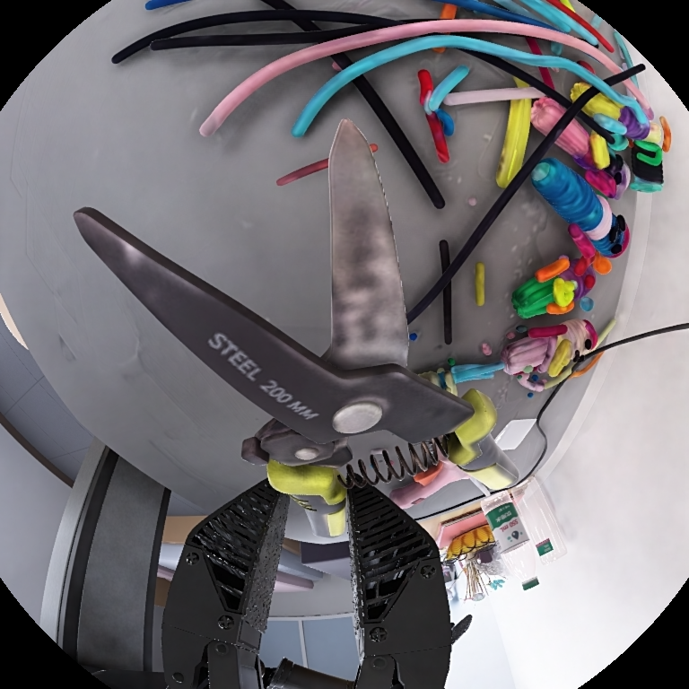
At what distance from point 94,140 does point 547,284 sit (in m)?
0.290

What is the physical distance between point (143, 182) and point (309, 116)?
91mm

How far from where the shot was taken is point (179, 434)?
21.8 cm

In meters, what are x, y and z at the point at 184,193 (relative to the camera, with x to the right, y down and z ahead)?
(-0.081, -0.077, 0.115)

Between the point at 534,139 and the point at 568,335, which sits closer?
the point at 534,139

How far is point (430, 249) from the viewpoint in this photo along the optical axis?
153 mm

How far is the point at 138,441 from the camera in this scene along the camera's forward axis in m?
0.220

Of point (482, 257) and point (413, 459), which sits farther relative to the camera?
point (482, 257)

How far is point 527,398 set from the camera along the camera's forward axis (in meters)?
0.258

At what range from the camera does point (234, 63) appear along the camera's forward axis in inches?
3.17

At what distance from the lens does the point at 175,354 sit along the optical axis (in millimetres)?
170

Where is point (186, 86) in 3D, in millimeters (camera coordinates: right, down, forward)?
(-76, -124, 82)

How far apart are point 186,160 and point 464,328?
0.655 ft

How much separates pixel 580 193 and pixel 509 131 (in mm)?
54

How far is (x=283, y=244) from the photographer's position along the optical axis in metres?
0.141

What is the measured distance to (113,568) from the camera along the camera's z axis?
20.5 cm

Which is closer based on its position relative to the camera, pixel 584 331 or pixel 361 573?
pixel 361 573
